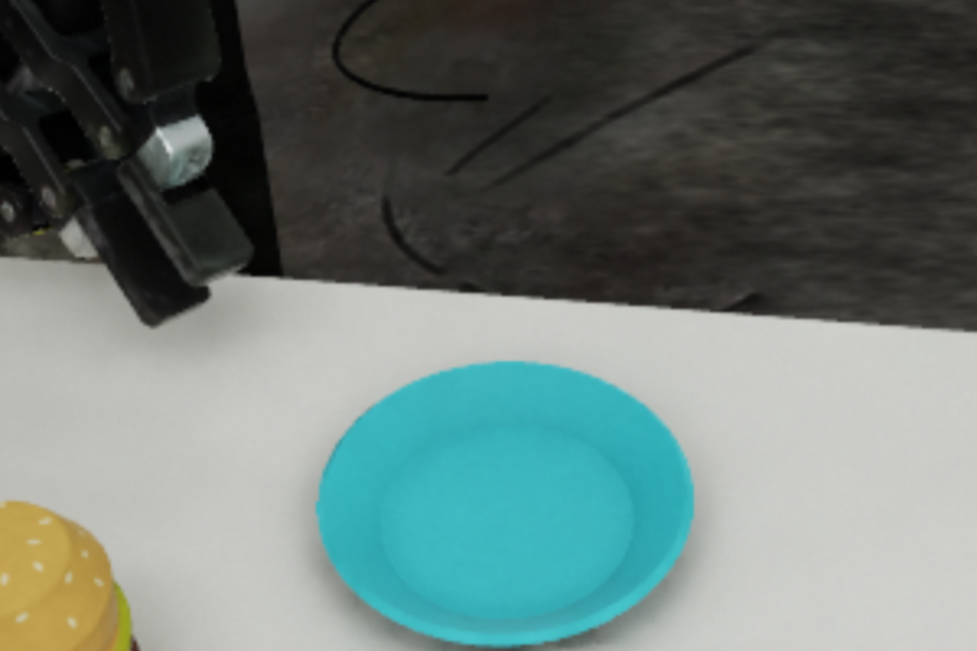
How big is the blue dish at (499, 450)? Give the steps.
True size ~ 9.5 cm
Edges: (315, 502), (692, 502)
Size in the image = 692 - 315 = 377 px
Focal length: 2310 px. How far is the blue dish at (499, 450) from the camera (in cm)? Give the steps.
Depth = focal length * true size / size in the image = 2310 * 9.5 / 377 = 58.2 cm
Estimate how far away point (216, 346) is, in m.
0.650
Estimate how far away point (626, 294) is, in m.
1.836
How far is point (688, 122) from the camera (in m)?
1.996
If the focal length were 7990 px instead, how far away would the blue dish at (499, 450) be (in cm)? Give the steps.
Depth = focal length * true size / size in the image = 7990 * 9.5 / 377 = 201.3 cm
